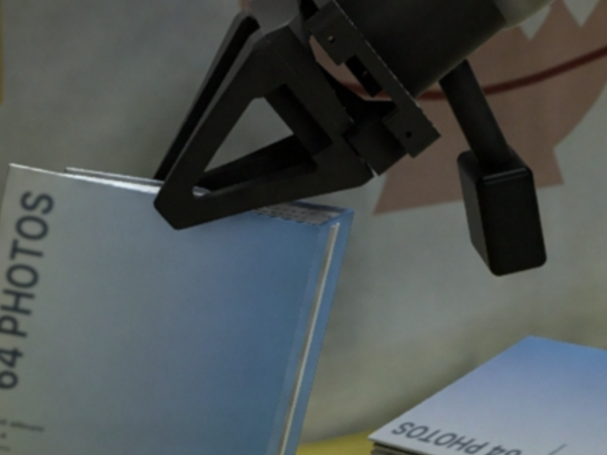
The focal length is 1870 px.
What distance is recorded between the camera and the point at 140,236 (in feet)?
2.326

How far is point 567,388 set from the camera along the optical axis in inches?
35.88

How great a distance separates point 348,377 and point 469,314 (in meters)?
0.078

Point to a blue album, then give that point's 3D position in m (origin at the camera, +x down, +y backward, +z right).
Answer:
(488, 436), at (0.099, -0.882, 0.087)

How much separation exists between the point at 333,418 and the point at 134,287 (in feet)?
0.945

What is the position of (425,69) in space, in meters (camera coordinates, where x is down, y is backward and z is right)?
(-0.059, -0.693, 0.045)

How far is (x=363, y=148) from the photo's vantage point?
0.684 m

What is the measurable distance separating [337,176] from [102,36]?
21.0 cm

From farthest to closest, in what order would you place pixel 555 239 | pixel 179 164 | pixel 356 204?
pixel 555 239
pixel 356 204
pixel 179 164

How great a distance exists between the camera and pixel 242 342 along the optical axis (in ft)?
2.376

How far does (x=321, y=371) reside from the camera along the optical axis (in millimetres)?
966

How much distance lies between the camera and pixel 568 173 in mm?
1009

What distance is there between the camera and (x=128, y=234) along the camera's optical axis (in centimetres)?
70.8

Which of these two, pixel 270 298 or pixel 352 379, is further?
pixel 352 379

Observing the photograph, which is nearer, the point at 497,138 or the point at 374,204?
the point at 497,138

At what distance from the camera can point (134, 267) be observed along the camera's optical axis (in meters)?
0.712

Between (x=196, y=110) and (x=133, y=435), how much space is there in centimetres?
12.9

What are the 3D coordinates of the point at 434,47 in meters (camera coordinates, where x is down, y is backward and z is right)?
(-0.066, -0.688, 0.048)
